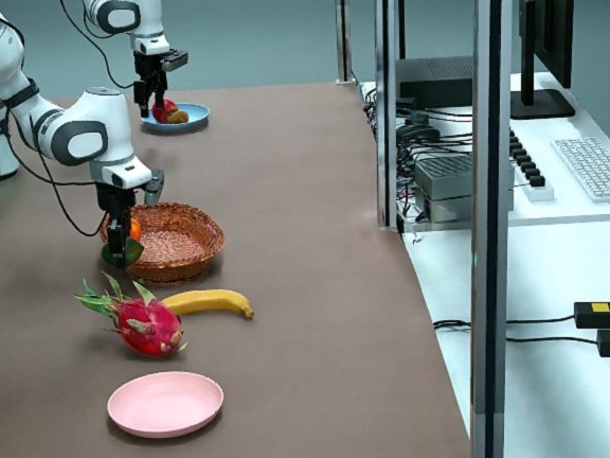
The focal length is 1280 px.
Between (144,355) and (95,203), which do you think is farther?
(95,203)

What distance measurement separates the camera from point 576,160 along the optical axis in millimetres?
3231

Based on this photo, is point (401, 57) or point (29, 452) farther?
point (401, 57)

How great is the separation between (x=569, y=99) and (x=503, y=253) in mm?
2255

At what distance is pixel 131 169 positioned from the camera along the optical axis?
2.453 metres

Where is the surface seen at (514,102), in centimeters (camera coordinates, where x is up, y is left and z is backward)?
(36.7, -60.7, -371.2)

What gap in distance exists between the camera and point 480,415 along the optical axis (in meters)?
1.693

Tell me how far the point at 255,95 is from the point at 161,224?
3.518 ft

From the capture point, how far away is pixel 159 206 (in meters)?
2.918

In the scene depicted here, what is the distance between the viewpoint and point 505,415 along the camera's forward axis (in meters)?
2.169

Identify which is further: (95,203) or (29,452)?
(95,203)

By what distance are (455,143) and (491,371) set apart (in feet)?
5.988

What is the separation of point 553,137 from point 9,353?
167.2 cm

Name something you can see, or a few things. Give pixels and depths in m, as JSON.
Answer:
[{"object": "keyboard", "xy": [591, 170], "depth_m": 3.165}, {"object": "pink plate", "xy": [196, 397], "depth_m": 2.249}, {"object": "green avocado", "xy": [132, 253], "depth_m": 2.551}, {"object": "yellow banana", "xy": [223, 297], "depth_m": 2.550}, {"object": "pink dragon fruit", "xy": [154, 326], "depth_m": 2.351}]

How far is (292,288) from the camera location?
2.644 m

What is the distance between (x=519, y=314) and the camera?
2508 millimetres

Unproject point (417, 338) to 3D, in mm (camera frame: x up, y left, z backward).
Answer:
(-208, -214, -2422)

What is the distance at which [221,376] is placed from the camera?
7.610ft
